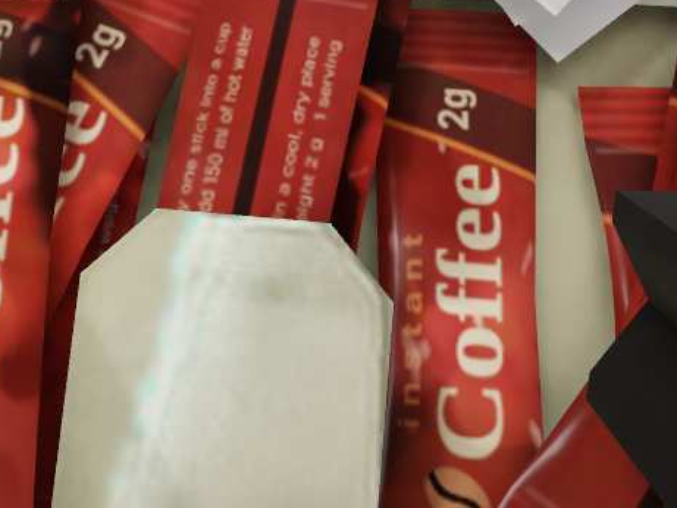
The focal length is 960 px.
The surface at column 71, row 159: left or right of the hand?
left
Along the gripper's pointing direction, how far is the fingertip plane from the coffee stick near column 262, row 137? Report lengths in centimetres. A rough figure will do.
3
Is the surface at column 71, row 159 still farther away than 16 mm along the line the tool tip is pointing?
yes
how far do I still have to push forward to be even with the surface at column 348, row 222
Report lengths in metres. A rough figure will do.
0.03
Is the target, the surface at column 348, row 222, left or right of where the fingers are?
right
